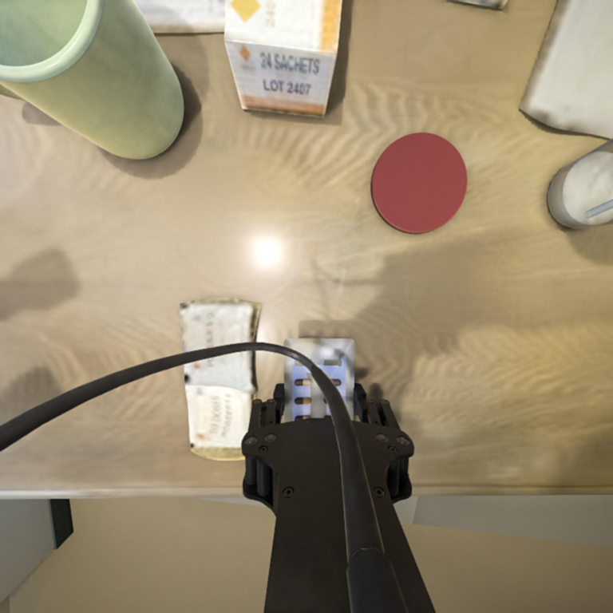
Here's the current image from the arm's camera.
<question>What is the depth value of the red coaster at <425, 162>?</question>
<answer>7.2 inches.</answer>
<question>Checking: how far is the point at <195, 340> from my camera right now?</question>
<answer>7.8 inches.</answer>
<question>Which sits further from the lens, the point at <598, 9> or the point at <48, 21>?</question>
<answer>The point at <598, 9>.</answer>
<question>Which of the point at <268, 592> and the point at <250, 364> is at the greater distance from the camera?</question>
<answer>The point at <250, 364>.</answer>
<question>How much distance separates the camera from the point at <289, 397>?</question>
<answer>6.7 inches.</answer>
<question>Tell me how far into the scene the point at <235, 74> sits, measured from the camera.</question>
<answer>6.0 inches.</answer>
